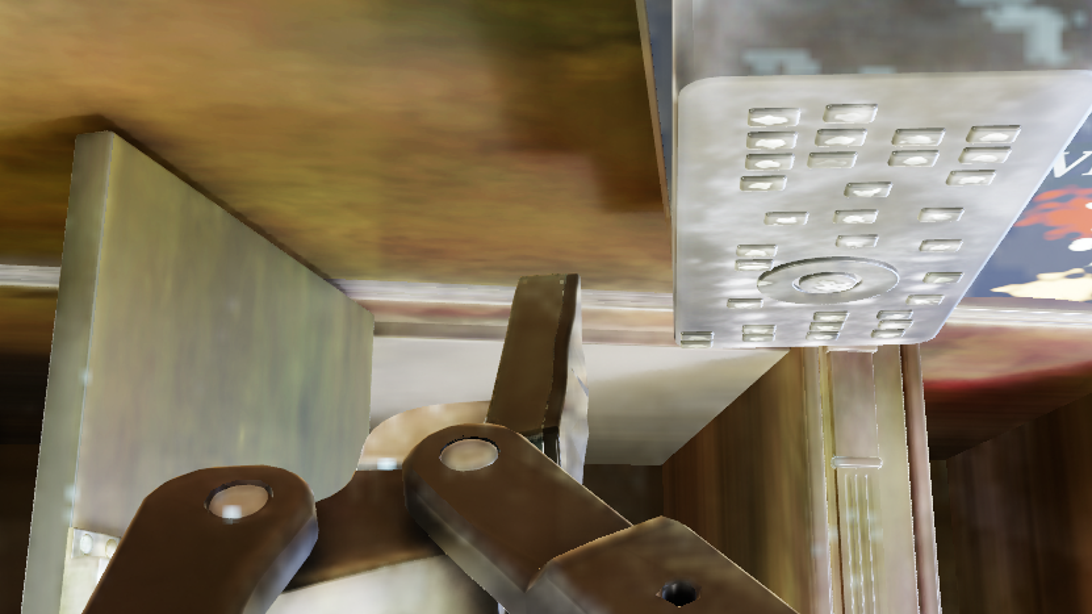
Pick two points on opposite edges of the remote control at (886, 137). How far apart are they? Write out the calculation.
Physical size ~ 5.8 cm
Endpoints: (672, 141), (1076, 134)
Size in pixels = sqrt((1076 - 672)**2 + (141 - 134)**2) = 404 px
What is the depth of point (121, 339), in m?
0.300
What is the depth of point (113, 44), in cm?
27.5
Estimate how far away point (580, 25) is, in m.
0.272
